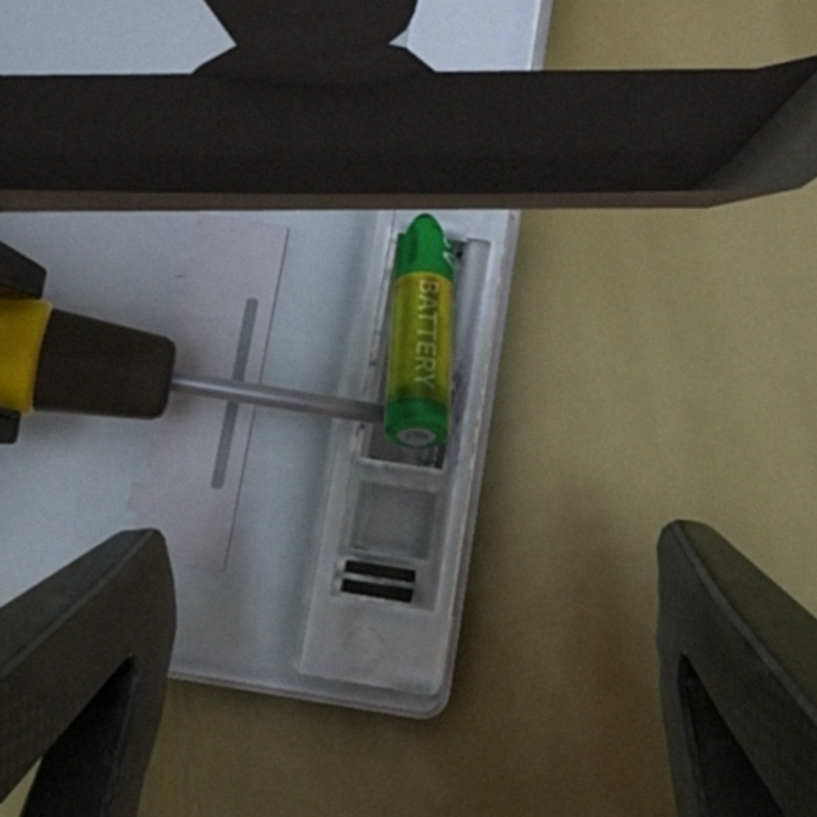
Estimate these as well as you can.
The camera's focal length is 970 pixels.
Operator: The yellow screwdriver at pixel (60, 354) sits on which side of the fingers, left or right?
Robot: left
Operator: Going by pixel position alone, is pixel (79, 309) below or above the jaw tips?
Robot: above
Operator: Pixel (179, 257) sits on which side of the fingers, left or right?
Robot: left
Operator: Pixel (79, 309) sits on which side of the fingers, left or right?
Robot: left
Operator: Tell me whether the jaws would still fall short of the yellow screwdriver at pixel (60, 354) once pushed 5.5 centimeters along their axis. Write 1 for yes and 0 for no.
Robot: 0
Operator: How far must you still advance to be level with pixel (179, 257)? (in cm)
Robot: 7.3 centimeters
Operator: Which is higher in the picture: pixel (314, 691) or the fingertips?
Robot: the fingertips
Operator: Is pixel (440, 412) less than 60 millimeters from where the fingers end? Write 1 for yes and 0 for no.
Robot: 1
